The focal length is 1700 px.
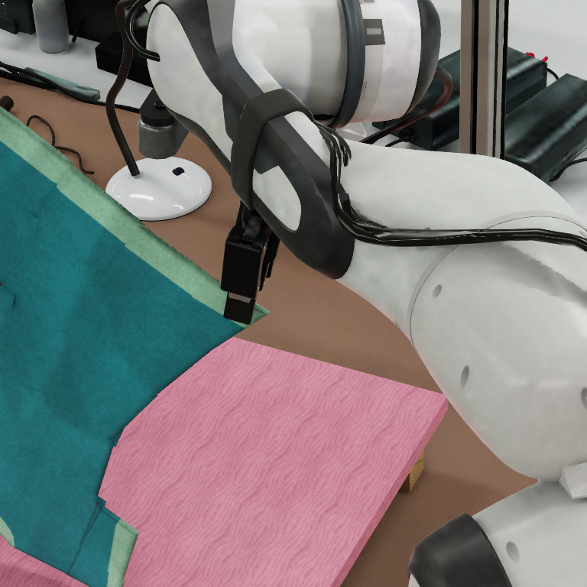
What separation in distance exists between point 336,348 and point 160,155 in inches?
34.54

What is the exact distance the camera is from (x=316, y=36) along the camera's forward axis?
1.024 metres

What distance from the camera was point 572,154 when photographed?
2.325 metres

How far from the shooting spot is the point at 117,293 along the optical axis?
1.355m

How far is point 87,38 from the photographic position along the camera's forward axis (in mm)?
2677

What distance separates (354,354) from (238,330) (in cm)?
70.2

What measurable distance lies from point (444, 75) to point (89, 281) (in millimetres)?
383

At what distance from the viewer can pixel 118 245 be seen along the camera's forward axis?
1324mm

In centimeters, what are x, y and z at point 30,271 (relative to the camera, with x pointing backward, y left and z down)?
(-137.5, 21.3, -1.8)

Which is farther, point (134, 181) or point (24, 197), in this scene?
point (134, 181)

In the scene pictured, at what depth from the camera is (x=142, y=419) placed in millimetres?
1801

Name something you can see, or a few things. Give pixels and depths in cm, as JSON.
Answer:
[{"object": "water bottle", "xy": [47, 19], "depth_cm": 260.9}, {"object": "desk lamp", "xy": [152, 186], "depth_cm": 227.4}]

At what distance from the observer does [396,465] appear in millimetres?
1726

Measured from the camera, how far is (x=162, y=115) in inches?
46.36

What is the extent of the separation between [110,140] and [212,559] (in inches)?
37.19

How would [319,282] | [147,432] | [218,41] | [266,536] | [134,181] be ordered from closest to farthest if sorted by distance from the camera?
[218,41]
[266,536]
[147,432]
[319,282]
[134,181]

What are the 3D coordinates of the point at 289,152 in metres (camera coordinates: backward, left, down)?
(-0.924, 0.002, -0.077)

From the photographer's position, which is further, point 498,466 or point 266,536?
point 498,466
